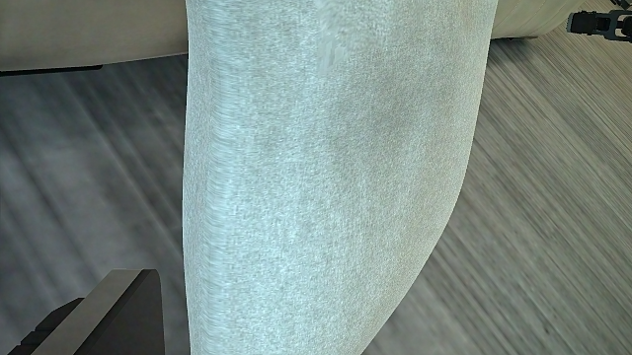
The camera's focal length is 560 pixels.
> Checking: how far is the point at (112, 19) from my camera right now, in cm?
40.9
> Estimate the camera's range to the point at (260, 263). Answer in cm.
27.4
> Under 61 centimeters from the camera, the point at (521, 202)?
no
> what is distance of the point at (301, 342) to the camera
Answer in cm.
30.5
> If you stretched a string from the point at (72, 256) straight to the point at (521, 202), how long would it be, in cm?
76.1
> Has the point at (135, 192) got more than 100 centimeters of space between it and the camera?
no
